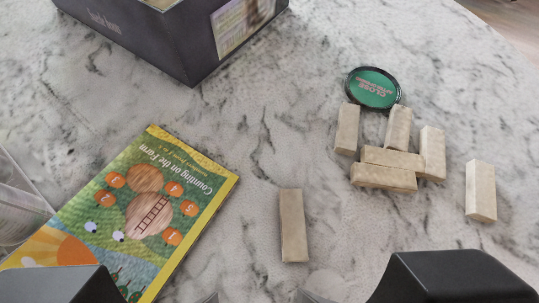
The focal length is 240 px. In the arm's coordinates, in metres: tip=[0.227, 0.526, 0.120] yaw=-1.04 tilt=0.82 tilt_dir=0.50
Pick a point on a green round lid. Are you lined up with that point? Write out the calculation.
Green round lid: at (384, 85)
Spot straight below the gripper: (255, 286)
Error right in the image ≈ 0.203 m
Error up in the image ≈ 0.262 m
Image right, in the arm's axes = (cos(yaw), sin(yaw)) = (cos(-1.04), sin(-1.04)) = (0.506, -0.862)
Image up, in the arm's axes = (-sin(yaw), cos(yaw)) = (0.862, 0.506)
Move = error right · image right + error up · image up = 0.203 · (0.506, -0.862) + 0.262 · (0.862, 0.506) = (0.329, -0.042) m
Goal = tip + move = (0.227, 0.526) + (0.329, -0.042) = (0.556, 0.484) m
Length of the move = √(0.329² + (-0.042)²) = 0.332 m
Lined up (within 0.02 m)? 0.332 ≥ 0.02, so no
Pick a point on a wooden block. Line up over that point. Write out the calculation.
Wooden block: at (292, 201)
Spot straight below the gripper: (255, 286)
Error right in the image ≈ 0.042 m
Error up in the image ≈ 0.082 m
Image right, in the arm's axes = (cos(yaw), sin(yaw)) = (cos(-1.04), sin(-1.04)) = (0.506, -0.862)
Image up, in the arm's axes = (-sin(yaw), cos(yaw)) = (0.862, 0.506)
Move = error right · image right + error up · image up = 0.042 · (0.506, -0.862) + 0.082 · (0.862, 0.506) = (0.092, 0.005) m
Goal = tip + move = (0.227, 0.526) + (0.092, 0.005) = (0.319, 0.531) m
Length of the move = √(0.092² + 0.005²) = 0.092 m
Lined up before moving (within 0.02 m)? 0.092 ≥ 0.02, so no
